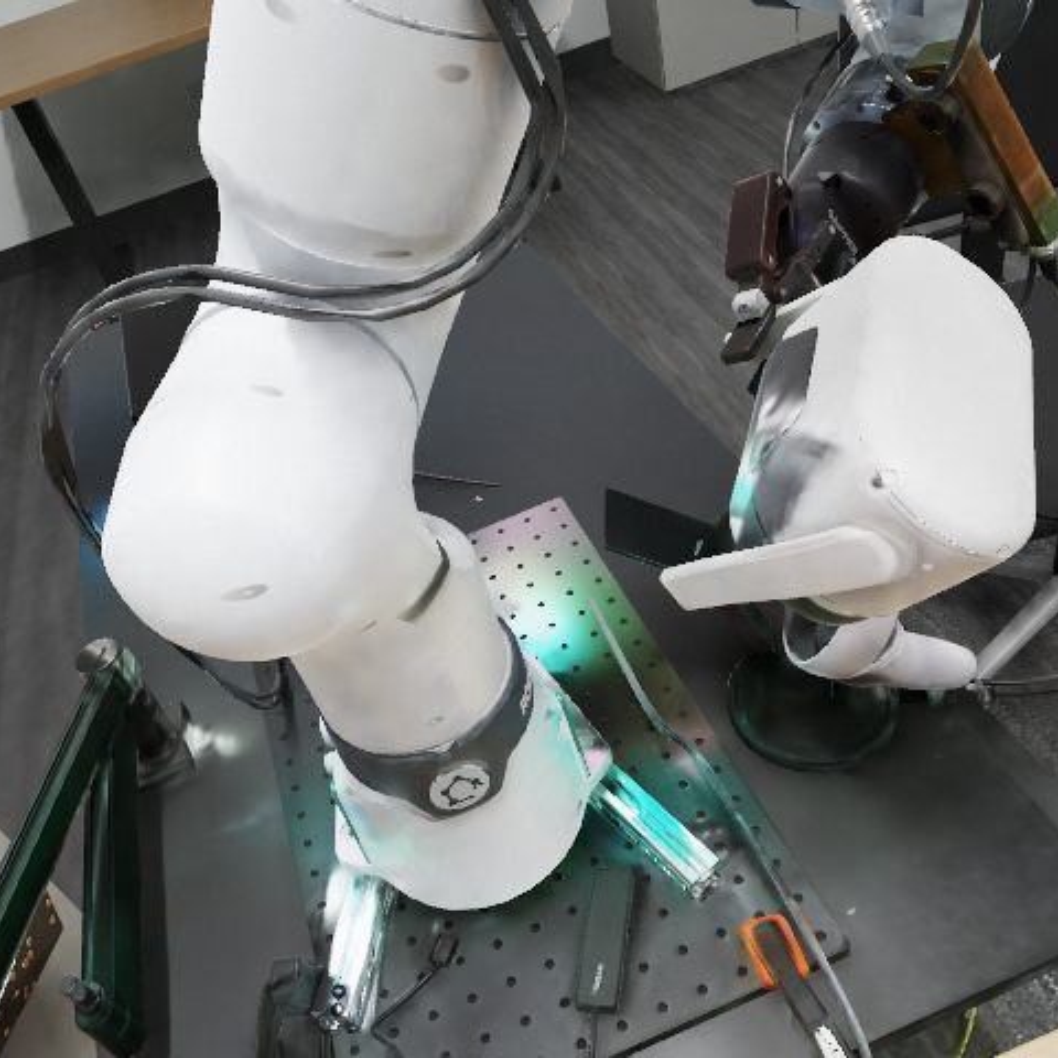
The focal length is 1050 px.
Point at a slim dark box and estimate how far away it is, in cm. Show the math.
Location: (607, 988)
Opposite edges: (594, 1013), (613, 868)
Span in the image = √((613 - 594)² + (1013 - 868)²) = 146 px
Actual span ≈ 8.7 cm
Distance = focal length × actual span / span in the image = 1050 × 8.7 / 146 = 62.6 cm
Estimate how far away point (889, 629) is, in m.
0.615
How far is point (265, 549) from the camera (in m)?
0.366
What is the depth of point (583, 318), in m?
1.171
